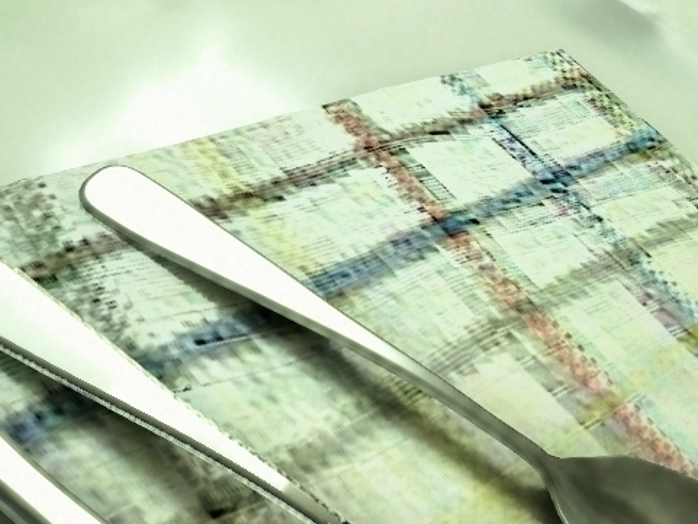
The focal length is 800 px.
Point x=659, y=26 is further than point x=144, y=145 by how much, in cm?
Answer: 12.7 cm
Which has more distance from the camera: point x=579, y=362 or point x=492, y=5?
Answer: point x=492, y=5
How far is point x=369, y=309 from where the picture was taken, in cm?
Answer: 17.7 cm
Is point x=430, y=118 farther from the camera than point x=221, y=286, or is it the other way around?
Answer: point x=430, y=118
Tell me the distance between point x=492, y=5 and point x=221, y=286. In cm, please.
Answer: 17.0 cm
